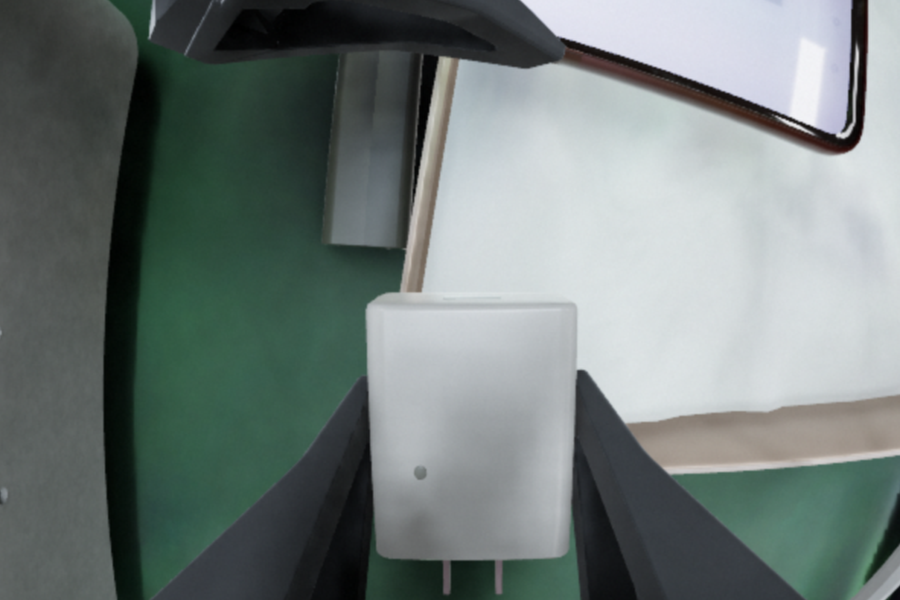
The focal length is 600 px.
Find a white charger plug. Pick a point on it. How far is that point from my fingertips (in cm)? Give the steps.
Where the fingertips would meet: at (471, 391), depth ≈ 13.4 cm
White charger plug: at (440, 369), depth ≈ 12.0 cm
Ahead = object depth - fingertip depth = 12.0 - 13.4 = -1.4 cm
Right of the fingertips ≈ -0.6 cm
Down from the fingertips ≈ -0.8 cm
Distance = √(ahead² + right² + down²) = √((-1.4)² + (-0.6)² + (-0.8)²) = 1.7 cm
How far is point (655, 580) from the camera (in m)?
0.069
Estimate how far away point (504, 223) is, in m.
0.212
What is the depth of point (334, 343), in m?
0.386
